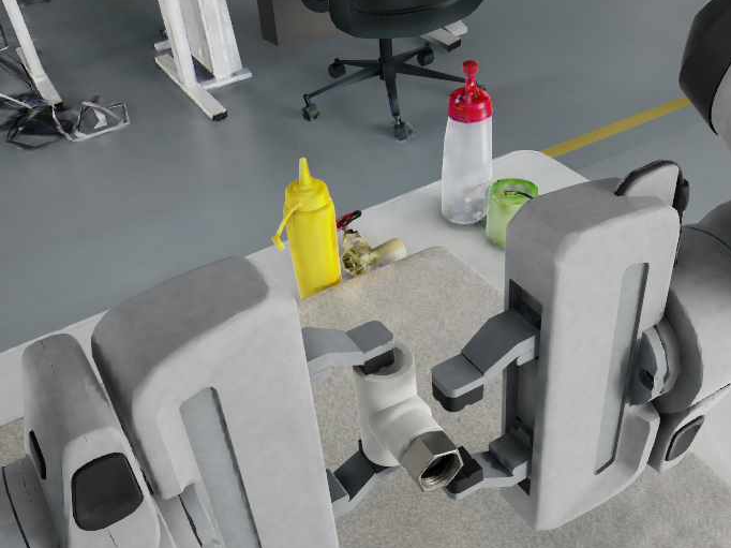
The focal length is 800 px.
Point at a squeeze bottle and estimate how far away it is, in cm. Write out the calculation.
Pixel: (464, 160)
Endpoints: (465, 223), (468, 60)
Size in pixels = √((468 - 465)² + (223 - 60)²) = 163 px
True size ≈ 19.3 cm
Distance = focal length × true size / size in pixels = 800 × 19.3 / 163 = 94.7 cm
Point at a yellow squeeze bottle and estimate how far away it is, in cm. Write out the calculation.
Pixel: (321, 239)
Endpoints: (290, 253), (337, 244)
Size in pixels = √((337 - 290)² + (253 - 244)²) = 48 px
True size ≈ 4.7 cm
Distance = focal length × true size / size in pixels = 800 × 4.7 / 48 = 78.3 cm
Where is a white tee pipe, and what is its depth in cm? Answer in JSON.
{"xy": [436, 460], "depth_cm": 37.0}
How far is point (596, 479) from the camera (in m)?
0.44
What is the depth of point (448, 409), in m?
0.35
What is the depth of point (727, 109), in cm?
37.0
